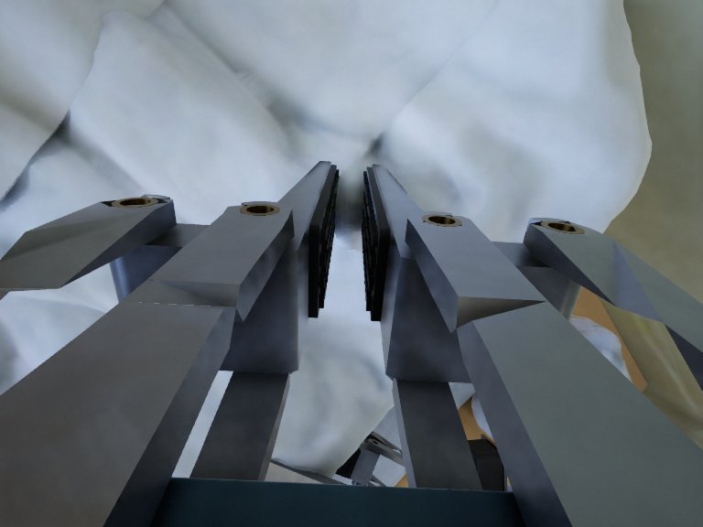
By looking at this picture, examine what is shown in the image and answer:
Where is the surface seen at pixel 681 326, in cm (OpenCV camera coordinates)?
(3.0, 0.6, 3.2)

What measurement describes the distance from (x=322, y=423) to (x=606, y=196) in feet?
0.56

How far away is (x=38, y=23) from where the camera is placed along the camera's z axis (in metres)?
0.12

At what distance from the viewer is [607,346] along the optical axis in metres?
0.39

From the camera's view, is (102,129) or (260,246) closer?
(260,246)

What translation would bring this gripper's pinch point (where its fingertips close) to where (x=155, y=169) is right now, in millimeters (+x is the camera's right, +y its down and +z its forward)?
(-82, -13, 15)

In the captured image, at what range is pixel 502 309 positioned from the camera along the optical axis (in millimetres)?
32

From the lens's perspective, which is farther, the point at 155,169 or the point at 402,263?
the point at 155,169

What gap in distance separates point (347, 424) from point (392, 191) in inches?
5.87

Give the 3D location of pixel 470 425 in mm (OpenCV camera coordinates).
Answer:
(155, 211, 460)

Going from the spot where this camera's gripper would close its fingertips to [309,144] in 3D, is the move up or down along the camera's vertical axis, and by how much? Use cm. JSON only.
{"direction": "up", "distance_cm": 2.5}

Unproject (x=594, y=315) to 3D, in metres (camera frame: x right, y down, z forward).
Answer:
(0.347, 0.074, 0.506)

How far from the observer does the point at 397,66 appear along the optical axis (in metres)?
0.16

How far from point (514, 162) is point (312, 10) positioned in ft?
0.35

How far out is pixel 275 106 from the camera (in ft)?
0.52

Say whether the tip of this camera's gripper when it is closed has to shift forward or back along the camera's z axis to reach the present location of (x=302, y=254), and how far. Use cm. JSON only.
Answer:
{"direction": "back", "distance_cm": 7.6}

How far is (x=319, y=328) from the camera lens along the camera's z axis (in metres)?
0.20

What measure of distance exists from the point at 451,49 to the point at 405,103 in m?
0.03

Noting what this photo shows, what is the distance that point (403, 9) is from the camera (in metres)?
0.15

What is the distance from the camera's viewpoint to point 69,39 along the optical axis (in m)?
0.13

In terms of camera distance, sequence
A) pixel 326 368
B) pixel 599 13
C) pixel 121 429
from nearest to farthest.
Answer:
pixel 121 429
pixel 599 13
pixel 326 368

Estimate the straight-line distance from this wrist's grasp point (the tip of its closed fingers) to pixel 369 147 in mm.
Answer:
32

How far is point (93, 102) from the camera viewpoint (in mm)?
138

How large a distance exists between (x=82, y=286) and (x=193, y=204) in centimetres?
6.3

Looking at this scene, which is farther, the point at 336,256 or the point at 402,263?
the point at 336,256

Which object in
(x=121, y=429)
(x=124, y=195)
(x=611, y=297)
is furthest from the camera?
(x=124, y=195)

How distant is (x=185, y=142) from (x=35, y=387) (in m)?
0.14
